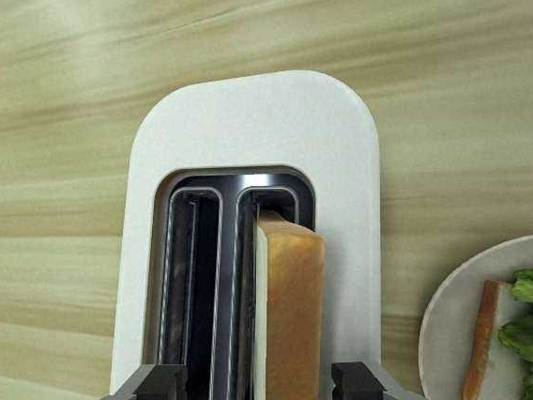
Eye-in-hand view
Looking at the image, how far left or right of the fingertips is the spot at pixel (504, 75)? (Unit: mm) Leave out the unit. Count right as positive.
235
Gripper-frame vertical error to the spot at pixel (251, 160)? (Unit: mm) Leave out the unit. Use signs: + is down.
-87
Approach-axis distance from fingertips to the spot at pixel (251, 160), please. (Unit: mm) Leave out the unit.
22
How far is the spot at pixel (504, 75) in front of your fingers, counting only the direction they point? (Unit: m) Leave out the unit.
0.116
